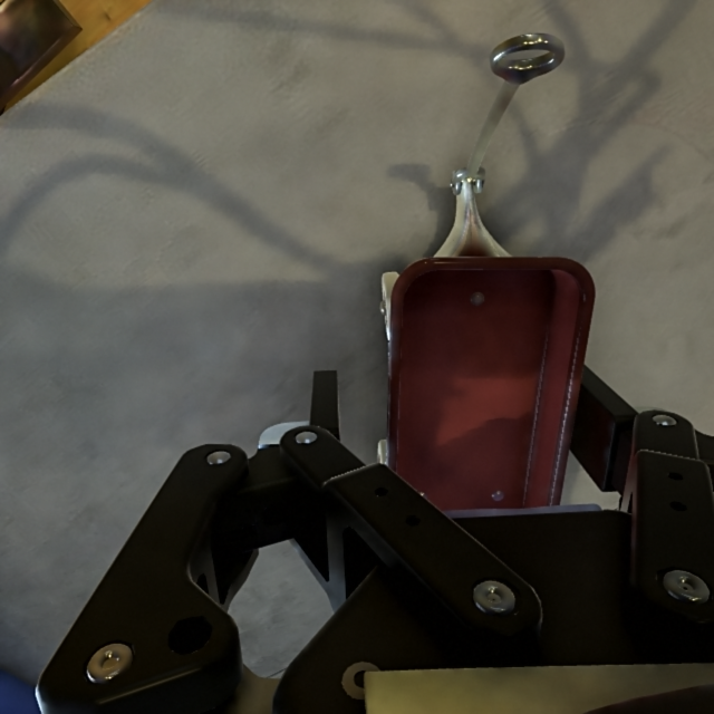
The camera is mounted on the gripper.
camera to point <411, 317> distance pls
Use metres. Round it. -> approx. 0.15 metres
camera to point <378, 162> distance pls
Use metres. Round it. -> approx. 0.16 metres
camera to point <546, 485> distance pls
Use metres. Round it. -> approx. 0.16 metres
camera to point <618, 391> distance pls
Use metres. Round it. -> approx. 0.19 metres
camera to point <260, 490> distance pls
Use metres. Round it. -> approx. 0.11 metres
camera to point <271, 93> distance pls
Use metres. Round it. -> approx. 0.15 metres
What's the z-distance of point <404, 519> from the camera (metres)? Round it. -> approx. 0.09 metres
